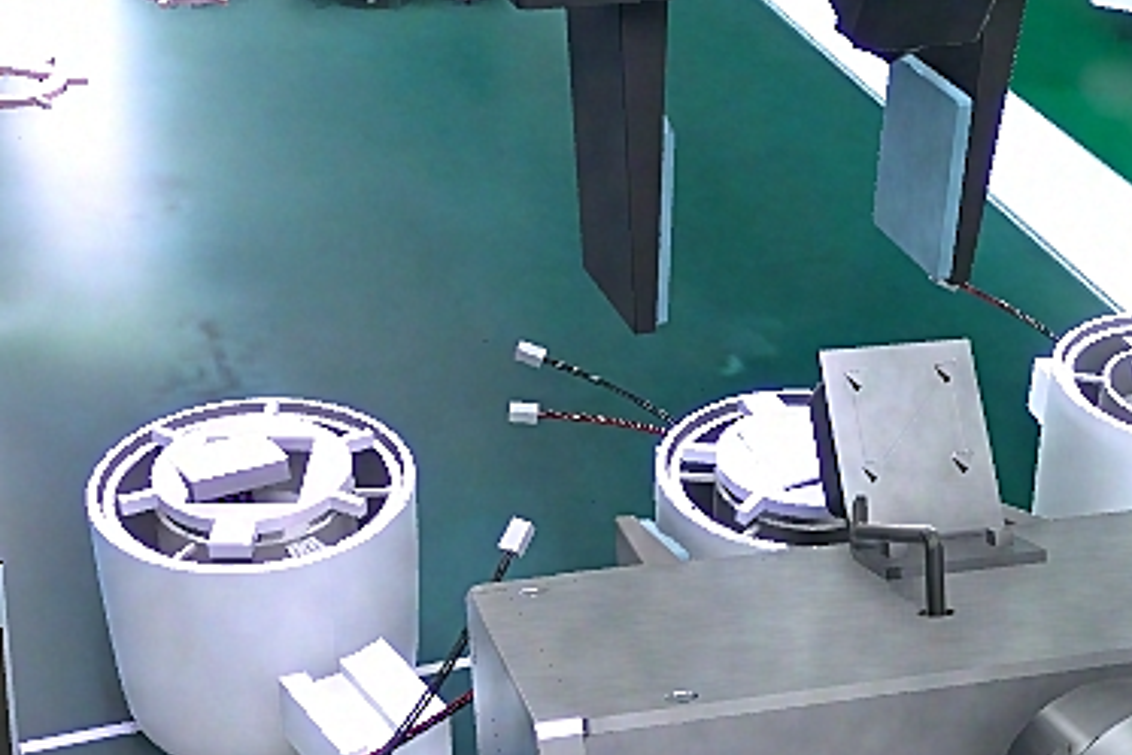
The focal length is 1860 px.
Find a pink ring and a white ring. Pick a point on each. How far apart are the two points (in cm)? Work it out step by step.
Pink ring: pixel (40, 98), depth ≈ 64.1 cm
White ring: pixel (317, 498), depth ≈ 35.4 cm
Difference across the image ≈ 21.0 cm
Depth difference = 64.1 - 35.4 = 28.7 cm
Straight-line distance = √(difference across the image² + depth difference²) = √(21.0² + 28.7²) = 35.6 cm
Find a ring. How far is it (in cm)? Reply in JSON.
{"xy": [738, 459], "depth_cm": 37.5}
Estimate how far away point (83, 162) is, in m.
0.607
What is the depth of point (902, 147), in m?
0.373
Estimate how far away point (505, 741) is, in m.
0.262
